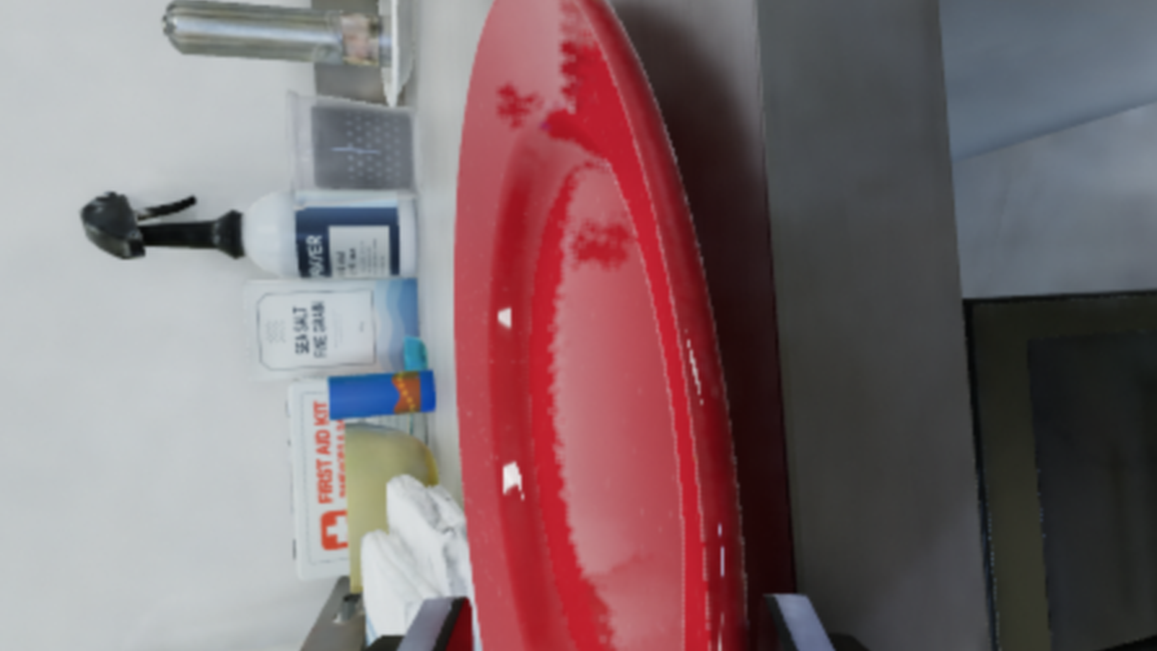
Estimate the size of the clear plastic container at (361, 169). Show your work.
Actual span ≈ 11.3 cm
Edges: (287, 149), (422, 149)
Apparent span = 422 - 287 = 135 px
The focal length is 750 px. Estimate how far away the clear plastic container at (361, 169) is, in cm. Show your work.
Distance = focal length * actual span / apparent span = 750 * 11.3 / 135 = 62.8 cm
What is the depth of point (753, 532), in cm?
13.6
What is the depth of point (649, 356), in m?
0.172
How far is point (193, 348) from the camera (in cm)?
80.9
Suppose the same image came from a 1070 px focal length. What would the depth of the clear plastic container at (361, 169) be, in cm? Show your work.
Distance = focal length * actual span / apparent span = 1070 * 11.3 / 135 = 89.6 cm
